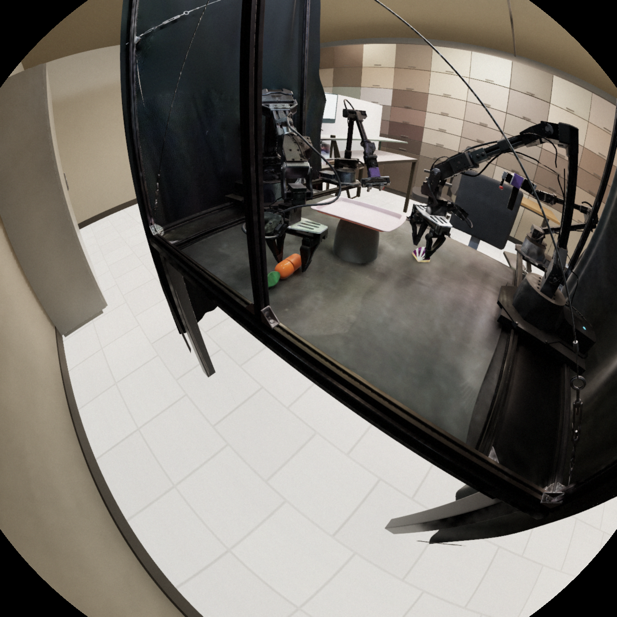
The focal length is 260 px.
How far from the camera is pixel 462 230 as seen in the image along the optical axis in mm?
1471

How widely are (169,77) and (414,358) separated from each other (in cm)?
101.7

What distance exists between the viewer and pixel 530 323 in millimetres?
441

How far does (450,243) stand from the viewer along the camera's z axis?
31.43 inches

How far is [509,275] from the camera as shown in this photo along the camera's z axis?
0.67 metres

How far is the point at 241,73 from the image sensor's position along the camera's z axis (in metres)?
0.21

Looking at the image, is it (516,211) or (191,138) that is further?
(516,211)

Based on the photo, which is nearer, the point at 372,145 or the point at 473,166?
the point at 473,166

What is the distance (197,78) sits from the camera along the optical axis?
58.4 centimetres

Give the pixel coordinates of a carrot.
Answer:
(294,263)

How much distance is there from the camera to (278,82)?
32.31 inches

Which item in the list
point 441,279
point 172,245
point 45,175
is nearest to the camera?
point 441,279

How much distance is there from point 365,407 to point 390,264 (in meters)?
0.42

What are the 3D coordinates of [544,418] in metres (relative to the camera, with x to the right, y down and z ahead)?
(0.435, 0.203, 0.310)

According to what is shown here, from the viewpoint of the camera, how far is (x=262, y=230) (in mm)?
356

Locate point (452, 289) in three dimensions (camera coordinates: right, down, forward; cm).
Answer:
(36.4, -4.8, 58.9)

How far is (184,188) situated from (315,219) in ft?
1.61

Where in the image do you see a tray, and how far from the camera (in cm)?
[355, 215], 61.4 cm

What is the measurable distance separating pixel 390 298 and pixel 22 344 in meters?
1.50
